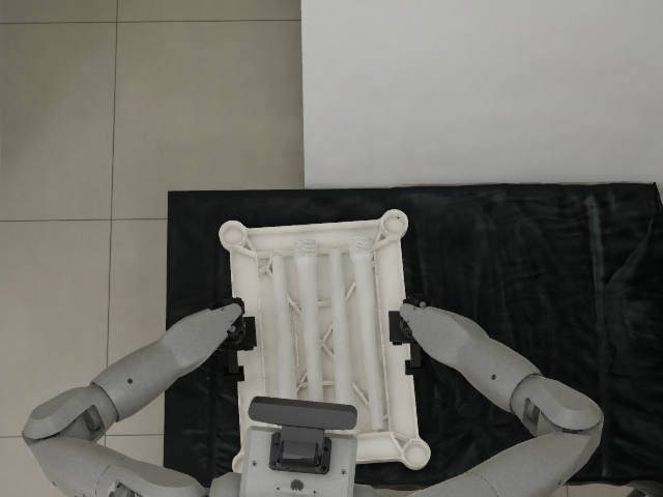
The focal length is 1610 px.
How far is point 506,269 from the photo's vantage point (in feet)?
11.725

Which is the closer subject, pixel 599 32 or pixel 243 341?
pixel 599 32

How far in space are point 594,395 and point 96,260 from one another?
4.983 feet

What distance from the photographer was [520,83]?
3131 mm

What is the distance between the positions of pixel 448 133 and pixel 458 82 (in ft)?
0.825

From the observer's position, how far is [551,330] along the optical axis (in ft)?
11.577

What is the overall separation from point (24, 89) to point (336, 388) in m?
1.596

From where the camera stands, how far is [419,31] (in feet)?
9.552

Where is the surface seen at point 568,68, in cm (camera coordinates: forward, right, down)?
(307.2, 45.2, -34.3)

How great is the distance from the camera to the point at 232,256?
3577 millimetres

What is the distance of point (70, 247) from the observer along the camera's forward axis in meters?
4.373

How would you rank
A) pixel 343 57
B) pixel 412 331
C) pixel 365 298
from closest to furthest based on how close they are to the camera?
1. pixel 343 57
2. pixel 412 331
3. pixel 365 298

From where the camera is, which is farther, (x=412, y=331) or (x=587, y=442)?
(x=412, y=331)

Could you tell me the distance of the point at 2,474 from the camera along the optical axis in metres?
4.171

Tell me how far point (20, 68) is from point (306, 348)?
155.3 cm

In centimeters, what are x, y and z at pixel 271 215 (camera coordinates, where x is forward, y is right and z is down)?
(361.0, -13.4, -7.3)

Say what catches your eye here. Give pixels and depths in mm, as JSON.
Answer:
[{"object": "white table leg", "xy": [346, 386], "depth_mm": 3404}]

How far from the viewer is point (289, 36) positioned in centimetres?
458.5
